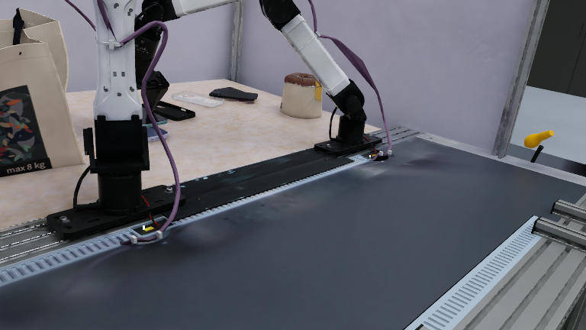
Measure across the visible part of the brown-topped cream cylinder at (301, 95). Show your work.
Real size ≈ 11.4 cm
Edges: (283, 93), (321, 98)
Apparent size = sqrt((321 - 283)^2 + (98 - 93)^2) = 38 px
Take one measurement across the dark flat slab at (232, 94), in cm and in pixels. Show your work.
Real size ≈ 14.9 cm
Edges: (209, 92), (256, 97)
Apparent size = sqrt((256 - 209)^2 + (97 - 92)^2) = 47 px
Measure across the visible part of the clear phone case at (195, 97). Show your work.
Real size ≈ 15.5 cm
Edges: (174, 93), (221, 103)
Apparent size = sqrt((221 - 174)^2 + (103 - 93)^2) = 48 px
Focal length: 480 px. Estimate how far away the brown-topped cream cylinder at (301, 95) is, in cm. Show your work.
Distance = focal length * real size / apparent size = 480 * 11.4 / 38 = 144.0 cm
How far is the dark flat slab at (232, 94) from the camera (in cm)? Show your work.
Distance = focal length * real size / apparent size = 480 * 14.9 / 47 = 152.2 cm
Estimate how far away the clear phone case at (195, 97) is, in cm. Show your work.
Distance = focal length * real size / apparent size = 480 * 15.5 / 48 = 155.0 cm
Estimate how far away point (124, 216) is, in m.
0.71
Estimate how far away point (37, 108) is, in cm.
83.3
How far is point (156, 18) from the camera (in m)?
0.98
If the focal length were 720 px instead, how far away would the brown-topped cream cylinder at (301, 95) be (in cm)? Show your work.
Distance = focal length * real size / apparent size = 720 * 11.4 / 38 = 216.0 cm
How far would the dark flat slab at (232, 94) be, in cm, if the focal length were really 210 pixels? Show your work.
Distance = focal length * real size / apparent size = 210 * 14.9 / 47 = 66.6 cm
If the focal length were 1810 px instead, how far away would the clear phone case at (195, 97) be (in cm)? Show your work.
Distance = focal length * real size / apparent size = 1810 * 15.5 / 48 = 584.5 cm
